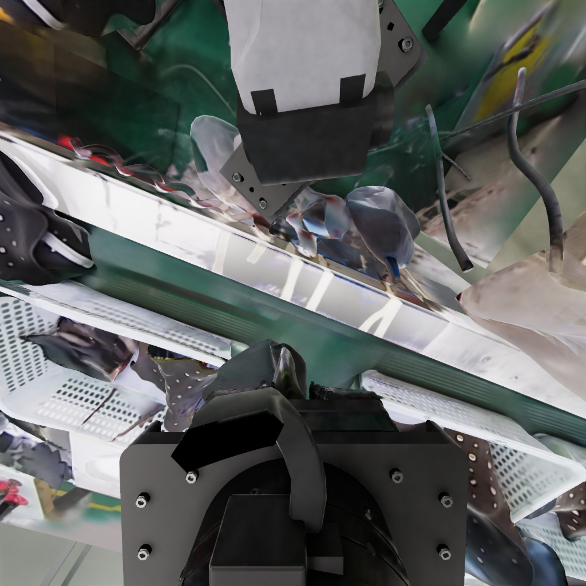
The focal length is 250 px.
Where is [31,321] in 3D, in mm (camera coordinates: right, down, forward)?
(-437, 47, 418)

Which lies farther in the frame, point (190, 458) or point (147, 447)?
point (147, 447)

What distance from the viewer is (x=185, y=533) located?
0.074 meters

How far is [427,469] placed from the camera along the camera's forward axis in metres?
0.073

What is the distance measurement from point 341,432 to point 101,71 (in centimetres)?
85.8

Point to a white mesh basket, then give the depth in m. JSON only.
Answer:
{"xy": [516, 457], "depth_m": 0.471}

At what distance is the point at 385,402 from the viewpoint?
35.9cm

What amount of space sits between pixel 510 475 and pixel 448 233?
1.552ft

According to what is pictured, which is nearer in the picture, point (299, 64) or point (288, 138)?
point (299, 64)

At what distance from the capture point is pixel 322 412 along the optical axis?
8.9 centimetres

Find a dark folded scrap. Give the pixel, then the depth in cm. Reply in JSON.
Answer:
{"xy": [59, 351], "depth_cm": 46.4}

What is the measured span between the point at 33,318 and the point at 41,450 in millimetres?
475

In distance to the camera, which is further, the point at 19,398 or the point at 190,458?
the point at 19,398

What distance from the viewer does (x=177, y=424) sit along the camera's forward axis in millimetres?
417

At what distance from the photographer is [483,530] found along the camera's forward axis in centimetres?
45.6

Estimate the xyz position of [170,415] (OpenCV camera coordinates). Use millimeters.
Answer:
(-205, 206, 420)

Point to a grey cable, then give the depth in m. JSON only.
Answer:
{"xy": [548, 95], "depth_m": 0.333}

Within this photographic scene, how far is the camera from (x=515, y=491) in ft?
1.510

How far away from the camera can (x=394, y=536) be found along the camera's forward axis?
74mm

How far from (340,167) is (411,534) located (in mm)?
165
